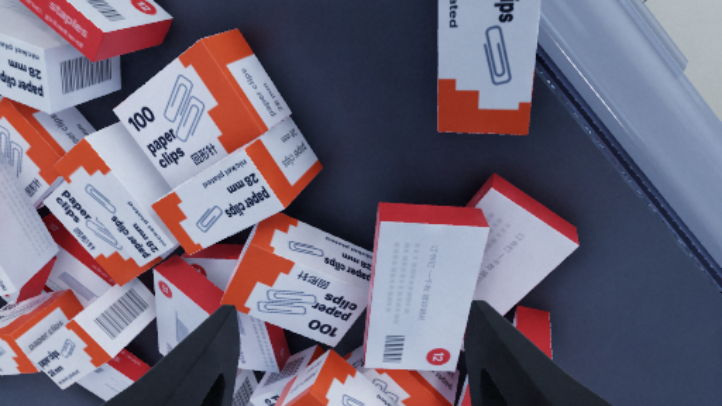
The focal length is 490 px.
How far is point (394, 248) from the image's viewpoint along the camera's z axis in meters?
0.161

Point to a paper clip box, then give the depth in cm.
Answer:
[100, 341], 21.4 cm

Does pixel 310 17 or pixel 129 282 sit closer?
pixel 310 17

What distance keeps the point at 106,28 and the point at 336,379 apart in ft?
0.501

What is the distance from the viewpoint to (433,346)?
0.184 m

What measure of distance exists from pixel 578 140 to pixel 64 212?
0.215 m

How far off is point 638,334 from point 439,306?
8.2 centimetres

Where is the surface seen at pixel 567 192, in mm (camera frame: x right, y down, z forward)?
(73, -4, 171)

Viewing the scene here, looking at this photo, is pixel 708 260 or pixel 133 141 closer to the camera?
pixel 708 260

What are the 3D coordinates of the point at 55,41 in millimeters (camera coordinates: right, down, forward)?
(-108, -57, 172)

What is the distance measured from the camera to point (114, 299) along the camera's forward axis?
227mm

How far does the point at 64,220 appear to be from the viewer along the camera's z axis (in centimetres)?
22.0

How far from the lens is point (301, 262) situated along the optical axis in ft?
0.594

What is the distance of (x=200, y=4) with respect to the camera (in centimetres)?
18.0

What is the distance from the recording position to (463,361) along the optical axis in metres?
0.221

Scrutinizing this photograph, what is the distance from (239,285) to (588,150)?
0.445ft

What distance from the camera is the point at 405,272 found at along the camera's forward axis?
166 millimetres
